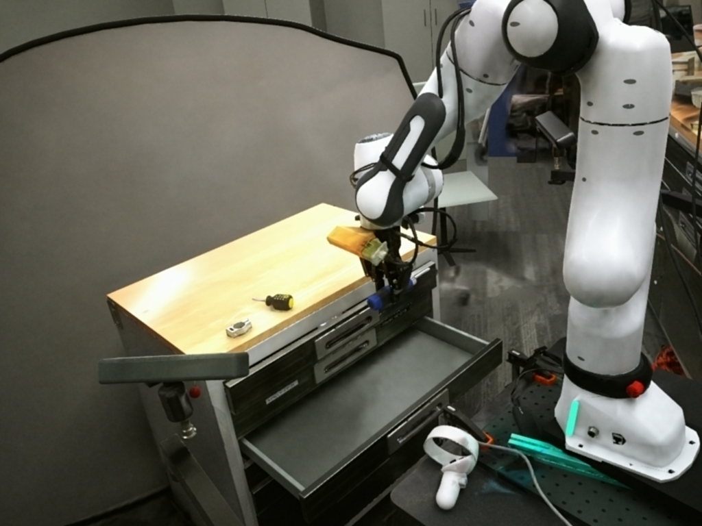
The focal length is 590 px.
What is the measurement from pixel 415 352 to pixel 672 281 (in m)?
1.17

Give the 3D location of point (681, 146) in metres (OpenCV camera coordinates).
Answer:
(1.121, -0.395, 2.018)

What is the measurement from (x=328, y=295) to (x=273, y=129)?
33.52 inches

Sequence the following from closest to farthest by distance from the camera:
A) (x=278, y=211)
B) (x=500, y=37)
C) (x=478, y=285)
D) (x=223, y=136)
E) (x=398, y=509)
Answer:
(x=500, y=37) < (x=398, y=509) < (x=223, y=136) < (x=278, y=211) < (x=478, y=285)

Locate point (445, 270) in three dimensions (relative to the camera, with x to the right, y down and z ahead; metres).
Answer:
(0.507, 0.042, 3.197)

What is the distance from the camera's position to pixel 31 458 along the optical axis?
71.63 inches

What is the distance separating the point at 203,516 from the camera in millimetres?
630

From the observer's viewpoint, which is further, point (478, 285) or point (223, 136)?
point (478, 285)

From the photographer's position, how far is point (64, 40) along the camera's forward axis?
1559 millimetres

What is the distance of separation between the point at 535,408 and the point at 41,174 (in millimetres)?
1370

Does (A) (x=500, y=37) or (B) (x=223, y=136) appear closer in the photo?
(A) (x=500, y=37)

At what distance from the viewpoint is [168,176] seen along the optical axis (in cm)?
180.8

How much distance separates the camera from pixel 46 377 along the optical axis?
1.77 m

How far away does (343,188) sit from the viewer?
2.16 metres

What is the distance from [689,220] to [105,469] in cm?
208.7

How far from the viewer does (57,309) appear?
1724 mm

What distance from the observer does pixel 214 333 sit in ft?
4.08
